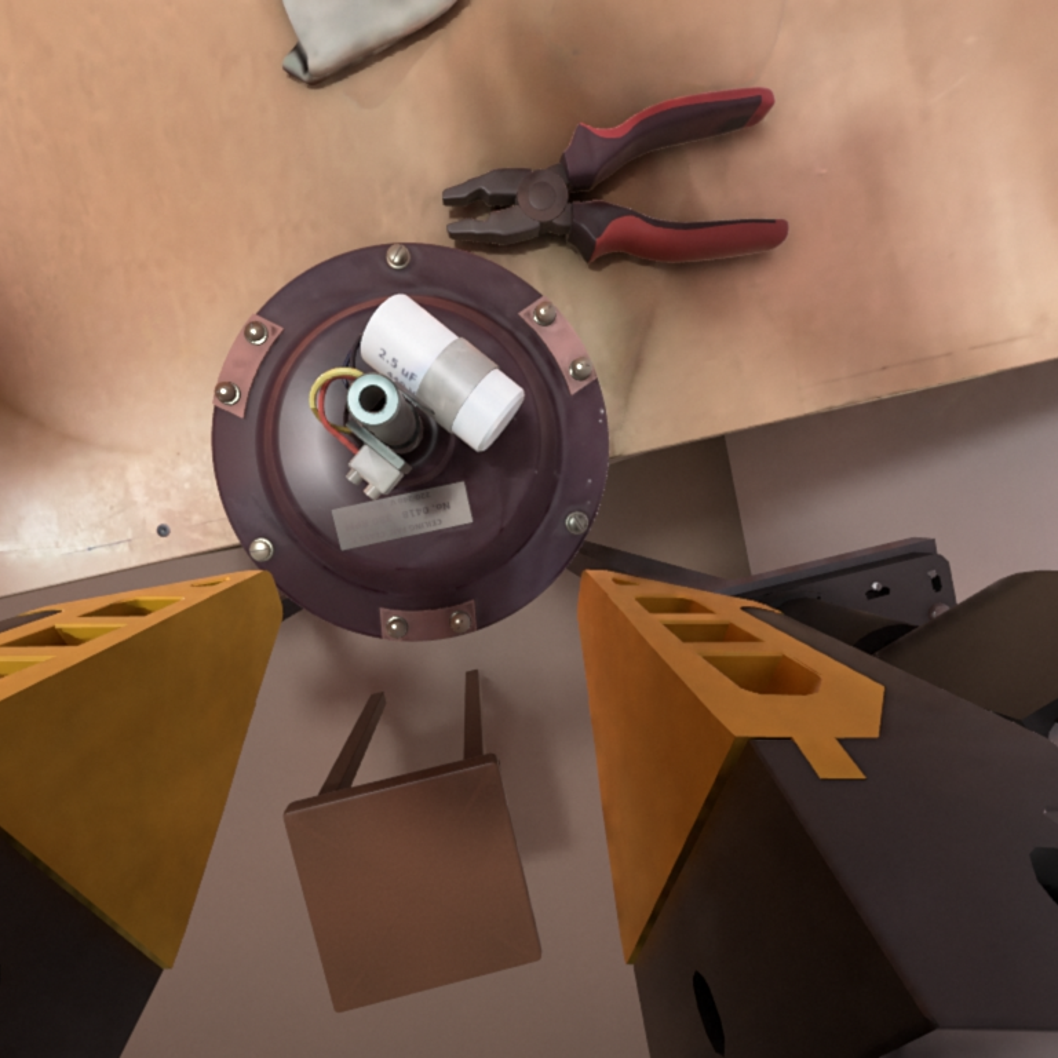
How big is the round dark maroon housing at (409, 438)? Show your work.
Actual span ≈ 18.2 cm
Endpoints: (409, 242), (409, 641)
Span in pixels = 641 - 242 = 399 px
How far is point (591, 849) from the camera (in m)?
1.096
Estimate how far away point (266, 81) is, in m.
0.226
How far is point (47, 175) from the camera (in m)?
0.223
